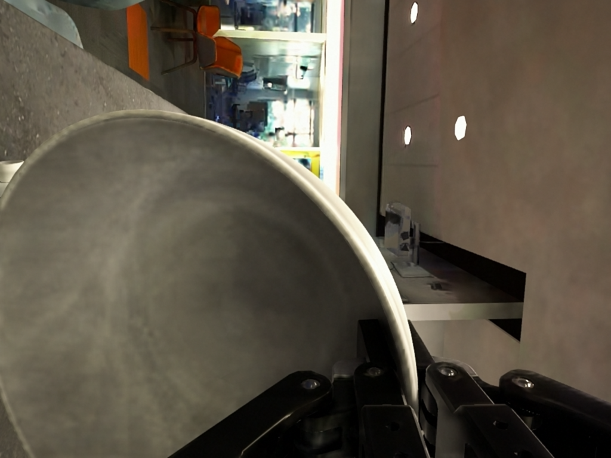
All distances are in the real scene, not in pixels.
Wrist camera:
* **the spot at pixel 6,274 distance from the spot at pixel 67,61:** 9.3 inches.
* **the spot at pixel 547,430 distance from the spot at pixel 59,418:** 7.5 inches.
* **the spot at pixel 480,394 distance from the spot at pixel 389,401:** 0.9 inches.
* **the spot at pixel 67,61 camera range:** 13.5 inches.
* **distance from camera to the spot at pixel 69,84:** 13.6 inches.
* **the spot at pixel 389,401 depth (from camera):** 4.2 inches.
